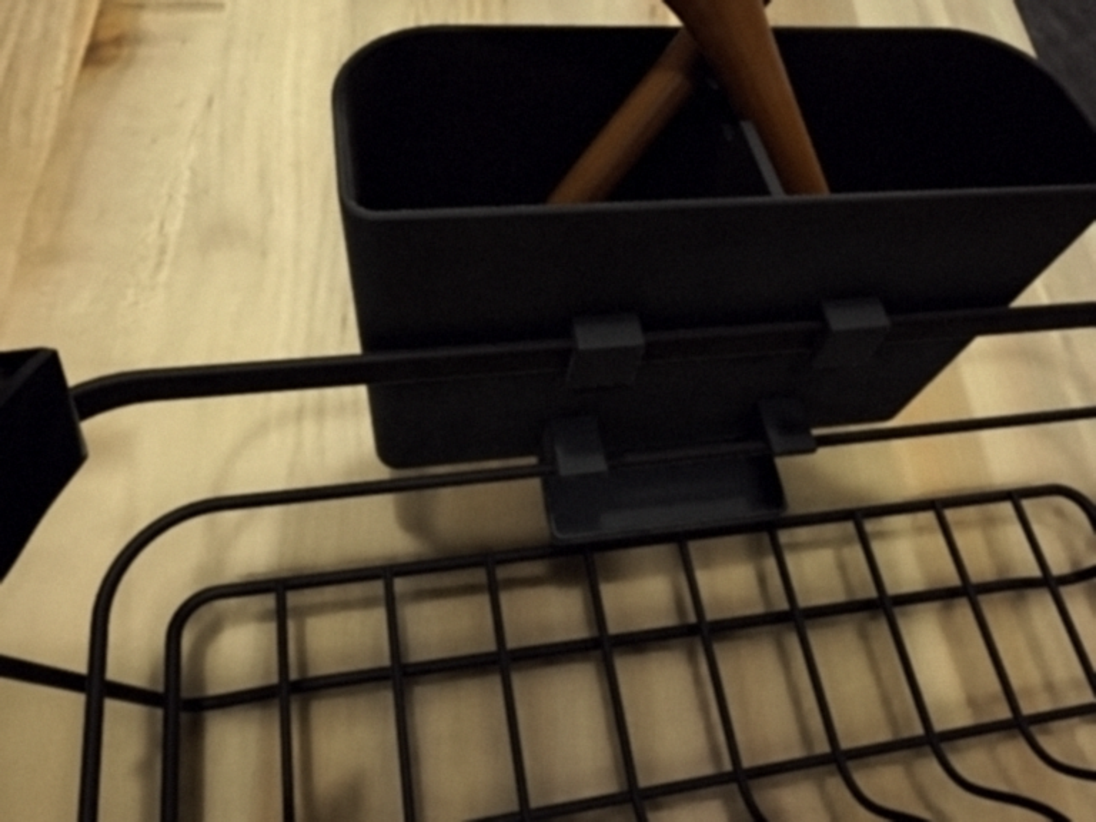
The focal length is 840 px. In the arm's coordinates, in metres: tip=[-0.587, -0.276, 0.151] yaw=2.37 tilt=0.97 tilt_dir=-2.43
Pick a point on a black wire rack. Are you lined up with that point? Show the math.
Black wire rack: pixel (92, 725)
Where the gripper would land if it went straight down: (478, 724)
Offset right in the image ≈ -0.078 m
Offset up in the image ≈ -0.007 m
Image right, in the arm's axes = (cos(yaw), sin(yaw)) = (cos(2.37), sin(2.37)) = (-0.717, 0.697)
Image up, in the arm's axes = (-sin(yaw), cos(yaw)) = (-0.697, -0.717)
Move = offset right * image right + offset up * image up = -0.078 * (-0.717, 0.697) + (-0.007) * (-0.697, -0.717) = (0.061, -0.049) m
Goal = tip + move = (-0.587, -0.276) + (0.061, -0.049) = (-0.526, -0.325) m
Length of the move = sqrt(0.061^2 + (-0.049)^2) = 0.078 m
Lined up (within 0.02 m)? 0.078 >= 0.02, so no
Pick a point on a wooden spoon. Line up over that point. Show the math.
Wooden spoon: pixel (598, 167)
Where the gripper would land if it went straight down: (478, 724)
Offset right in the image ≈ 0.014 m
Offset up in the image ≈ 0.096 m
Image right, in the arm's axes = (cos(yaw), sin(yaw)) = (cos(2.37), sin(2.37)) = (-0.717, 0.697)
Image up, in the arm's axes = (-sin(yaw), cos(yaw)) = (-0.697, -0.717)
Move = offset right * image right + offset up * image up = 0.014 * (-0.717, 0.697) + 0.096 * (-0.697, -0.717) = (-0.077, -0.059) m
Goal = tip + move = (-0.587, -0.276) + (-0.077, -0.059) = (-0.664, -0.335) m
Length of the move = sqrt((-0.077)^2 + (-0.059)^2) = 0.097 m
Lined up before moving (within 0.02 m)? 0.097 >= 0.02, so no
